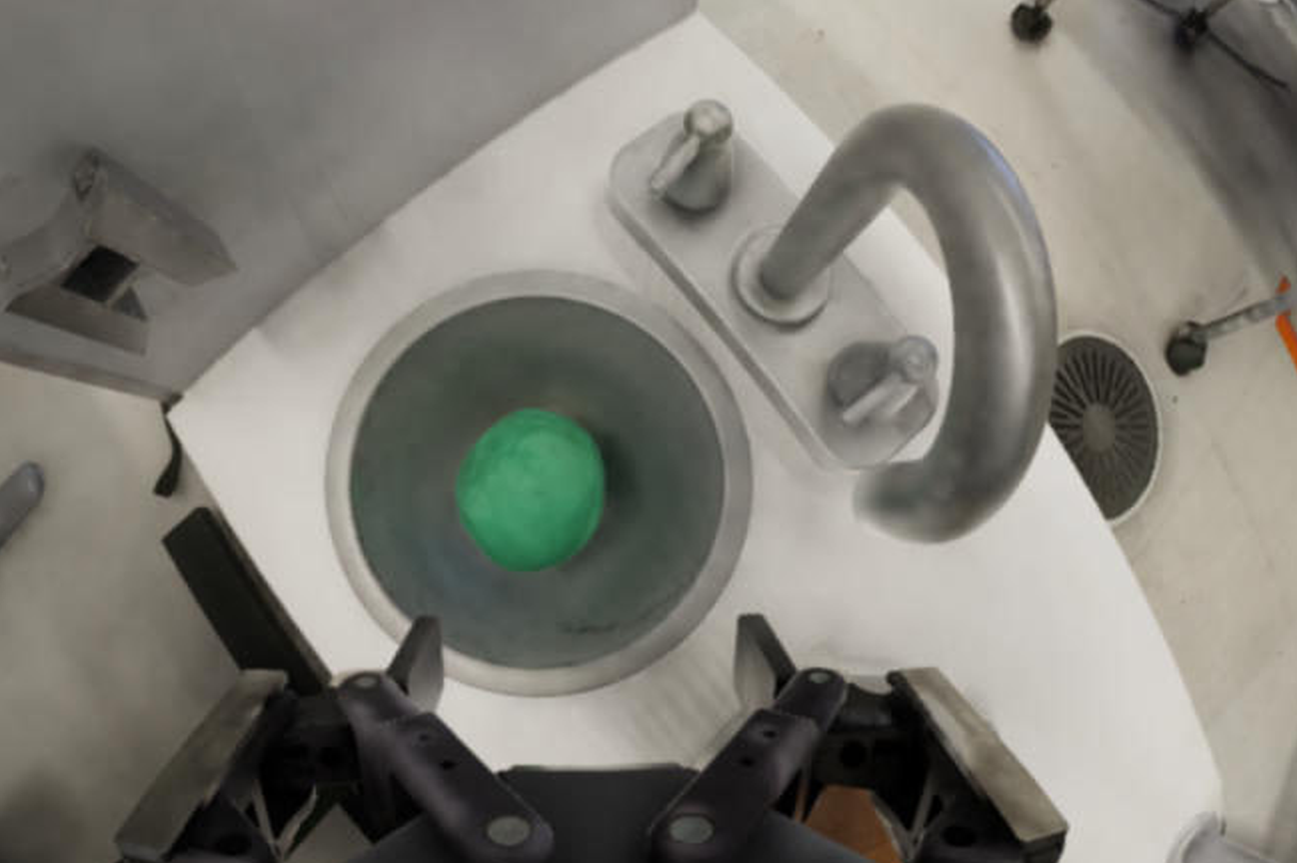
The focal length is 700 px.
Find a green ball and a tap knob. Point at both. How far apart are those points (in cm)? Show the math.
Green ball: at (542, 482), depth: about 25.9 cm
Tap knob: at (884, 378), depth: about 19.5 cm
Offset across the image: about 11.1 cm
Depth offset = 25.9 - 19.5 = 6.4 cm
Total distance = sqrt(offset across the image^2 + depth offset^2) = sqrt(11.1^2 + 6.4^2) = 12.8 cm
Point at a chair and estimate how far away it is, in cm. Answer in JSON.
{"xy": [1196, 30], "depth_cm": 68.3}
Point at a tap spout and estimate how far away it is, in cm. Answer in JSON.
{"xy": [996, 416], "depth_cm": 10.2}
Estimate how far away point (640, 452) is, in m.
0.310
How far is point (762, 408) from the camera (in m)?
0.259
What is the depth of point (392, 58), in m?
0.190
